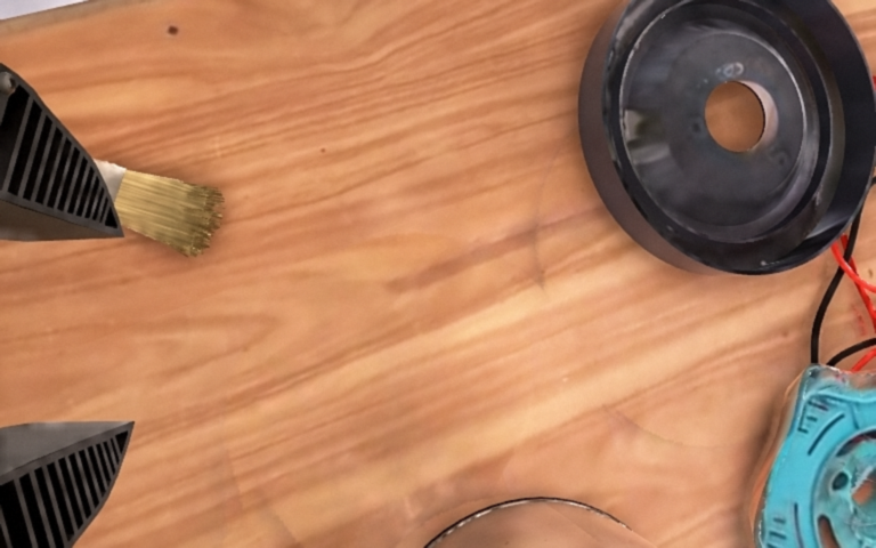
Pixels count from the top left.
### sideways move needed to align with the spot at (511, 505)?
94 millimetres to the right

### Project the fingertip-to-paintbrush vector onto the approach axis: how long is it?
132 millimetres

### what's the in-plane offset to the spot at (771, 1) from the tool tip's line
227 millimetres to the right, 162 millimetres up

### Is the paintbrush on the gripper's line, within 30 millimetres? (Y/N)
N

### For the gripper to line up with the spot at (832, 484), what vertical move in the gripper's own frame is needed?
80 millimetres down

### Is the gripper going to be short of the spot at (771, 1) even after moving 100 millimetres in the direction it points? (Y/N)
Y

### Estimate how far the spot at (832, 484) sits to the left or right of the gripper tips.
250 millimetres to the right

